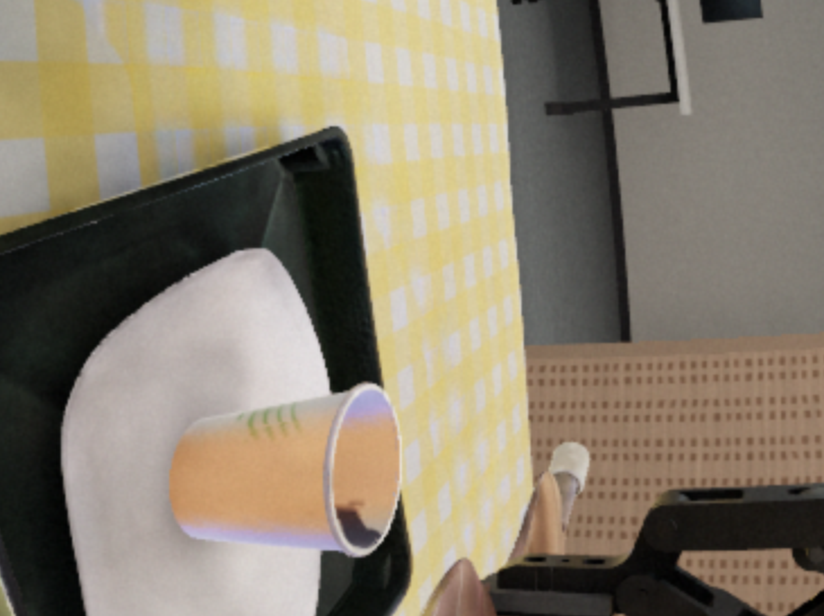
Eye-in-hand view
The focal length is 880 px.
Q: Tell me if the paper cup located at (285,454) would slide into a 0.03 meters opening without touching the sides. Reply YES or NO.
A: NO.
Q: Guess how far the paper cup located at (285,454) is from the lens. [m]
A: Roughly 0.325 meters from the viewpoint.
